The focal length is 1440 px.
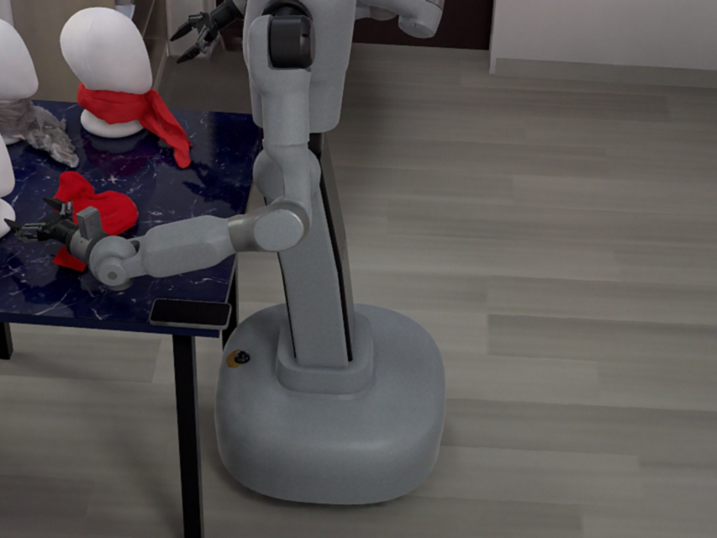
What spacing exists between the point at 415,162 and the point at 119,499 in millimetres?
1697

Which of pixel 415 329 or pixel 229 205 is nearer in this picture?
pixel 229 205

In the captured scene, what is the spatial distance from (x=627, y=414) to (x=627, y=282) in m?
0.569

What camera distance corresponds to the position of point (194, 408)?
3110mm

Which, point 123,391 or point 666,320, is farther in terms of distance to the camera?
point 666,320

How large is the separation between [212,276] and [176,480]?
0.784 m

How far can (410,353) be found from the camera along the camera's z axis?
3.566 metres

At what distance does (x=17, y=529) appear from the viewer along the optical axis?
343.9 cm

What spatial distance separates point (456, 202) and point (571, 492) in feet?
4.124

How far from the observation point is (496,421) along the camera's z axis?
377.5 cm

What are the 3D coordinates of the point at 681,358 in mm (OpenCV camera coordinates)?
(893, 248, 3993)

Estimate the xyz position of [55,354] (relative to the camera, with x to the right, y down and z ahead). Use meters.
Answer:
(-0.830, 0.233, 3.936)

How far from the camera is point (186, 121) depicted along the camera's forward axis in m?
3.470

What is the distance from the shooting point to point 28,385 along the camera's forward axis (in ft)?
12.582

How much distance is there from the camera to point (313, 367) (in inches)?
133.69

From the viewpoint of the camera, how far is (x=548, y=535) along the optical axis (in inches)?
136.54

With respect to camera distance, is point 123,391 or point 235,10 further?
point 123,391
